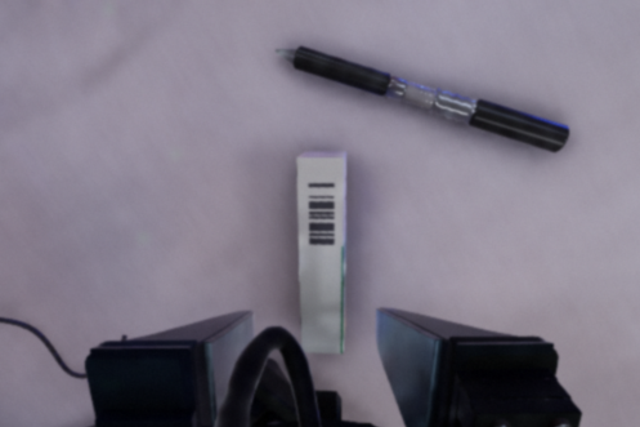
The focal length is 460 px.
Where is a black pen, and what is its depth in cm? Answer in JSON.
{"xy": [352, 75], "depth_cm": 19.5}
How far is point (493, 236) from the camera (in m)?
0.218
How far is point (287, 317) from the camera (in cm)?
24.4
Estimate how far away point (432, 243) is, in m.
0.223
